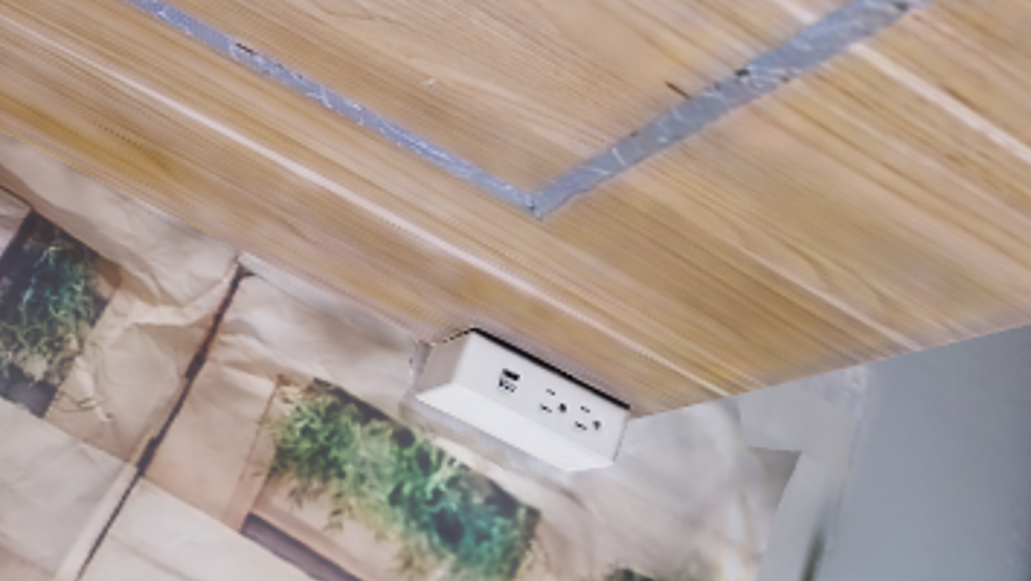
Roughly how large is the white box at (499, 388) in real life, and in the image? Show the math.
Actual size ≈ 15.3 cm
Edge pixels: (430, 354), (618, 447)
Size in the image = sqrt((618 - 430)^2 + (447 - 354)^2) = 210 px
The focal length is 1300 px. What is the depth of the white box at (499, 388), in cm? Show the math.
Depth = focal length * actual size / size in the image = 1300 * 15.3 / 210 = 94.7 cm
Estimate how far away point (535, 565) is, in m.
0.970
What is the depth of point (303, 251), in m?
0.915
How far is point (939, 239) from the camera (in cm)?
61.7
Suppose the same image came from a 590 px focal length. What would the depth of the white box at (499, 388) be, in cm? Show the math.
Depth = focal length * actual size / size in the image = 590 * 15.3 / 210 = 43.0 cm
